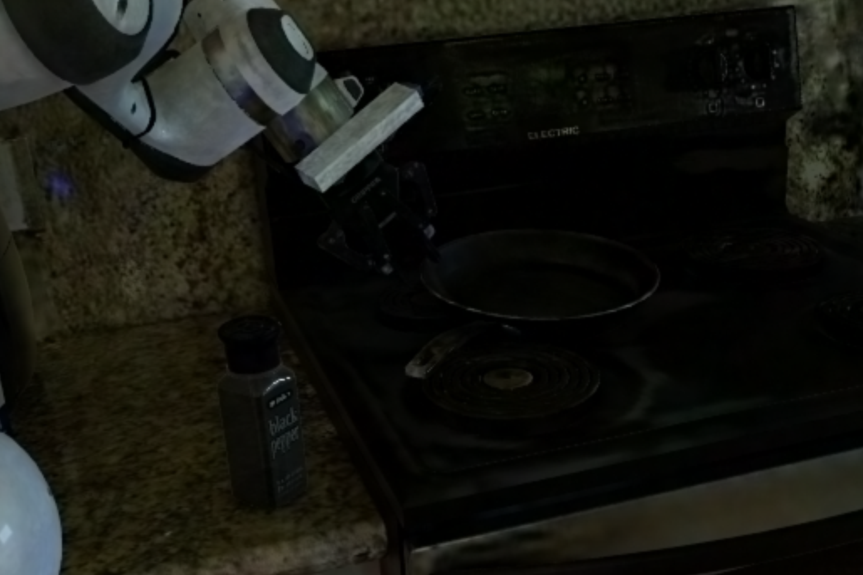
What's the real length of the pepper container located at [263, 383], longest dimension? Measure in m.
Roughly 0.178 m
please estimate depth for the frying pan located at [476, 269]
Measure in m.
Roughly 1.350 m
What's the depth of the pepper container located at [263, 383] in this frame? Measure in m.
Roughly 0.948 m
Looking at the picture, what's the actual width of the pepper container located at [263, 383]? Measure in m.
Roughly 0.070 m
